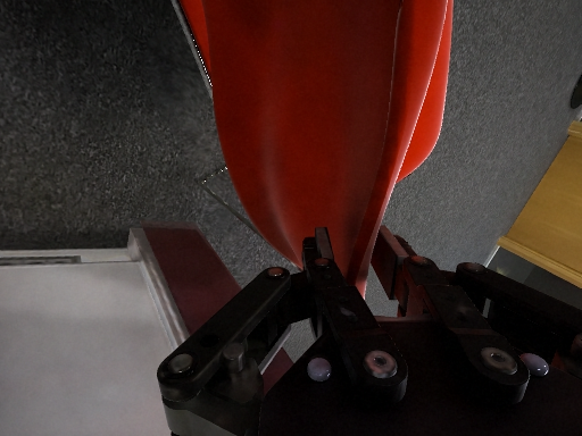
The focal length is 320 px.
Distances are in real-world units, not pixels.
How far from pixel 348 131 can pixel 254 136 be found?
15.6 centimetres

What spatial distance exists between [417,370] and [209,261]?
754mm

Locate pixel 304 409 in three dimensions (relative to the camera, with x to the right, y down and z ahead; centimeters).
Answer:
(0.3, 4.0, 6.6)

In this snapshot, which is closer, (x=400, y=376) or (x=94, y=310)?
(x=400, y=376)

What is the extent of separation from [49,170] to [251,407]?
32.26 inches

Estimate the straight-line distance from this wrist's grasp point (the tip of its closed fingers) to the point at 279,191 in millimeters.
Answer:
116

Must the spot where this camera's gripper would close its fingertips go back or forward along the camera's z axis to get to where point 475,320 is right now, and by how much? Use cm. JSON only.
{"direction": "back", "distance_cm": 8.5}

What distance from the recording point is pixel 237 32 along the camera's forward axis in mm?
267

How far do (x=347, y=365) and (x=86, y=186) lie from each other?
844mm

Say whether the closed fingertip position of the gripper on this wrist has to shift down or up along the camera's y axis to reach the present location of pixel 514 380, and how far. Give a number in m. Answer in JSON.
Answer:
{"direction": "down", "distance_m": 0.019}

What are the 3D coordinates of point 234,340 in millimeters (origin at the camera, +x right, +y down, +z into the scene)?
(-16, 34, 88)

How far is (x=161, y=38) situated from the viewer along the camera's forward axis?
2.276 feet

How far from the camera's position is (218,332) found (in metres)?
0.089

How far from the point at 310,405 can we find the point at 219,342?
0.030 metres

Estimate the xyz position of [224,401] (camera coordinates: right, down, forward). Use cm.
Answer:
(-1.6, 4.5, 7.8)

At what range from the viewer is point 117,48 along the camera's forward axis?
2.162 ft

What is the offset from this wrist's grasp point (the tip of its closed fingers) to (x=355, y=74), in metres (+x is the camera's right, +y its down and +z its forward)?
(-0.001, -0.082, -0.021)

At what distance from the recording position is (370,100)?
133mm

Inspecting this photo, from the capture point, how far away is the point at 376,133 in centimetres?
12.6

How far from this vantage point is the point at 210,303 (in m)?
0.650

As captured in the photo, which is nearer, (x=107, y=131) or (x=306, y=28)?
(x=306, y=28)

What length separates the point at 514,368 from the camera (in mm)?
66

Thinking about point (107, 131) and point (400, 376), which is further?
point (107, 131)

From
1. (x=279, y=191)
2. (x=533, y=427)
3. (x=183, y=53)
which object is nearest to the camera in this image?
(x=533, y=427)

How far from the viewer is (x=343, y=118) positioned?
0.169m

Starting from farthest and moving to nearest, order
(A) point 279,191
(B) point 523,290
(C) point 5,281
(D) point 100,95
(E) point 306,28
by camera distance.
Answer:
(D) point 100,95, (C) point 5,281, (A) point 279,191, (E) point 306,28, (B) point 523,290

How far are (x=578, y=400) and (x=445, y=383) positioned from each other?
0.026 meters
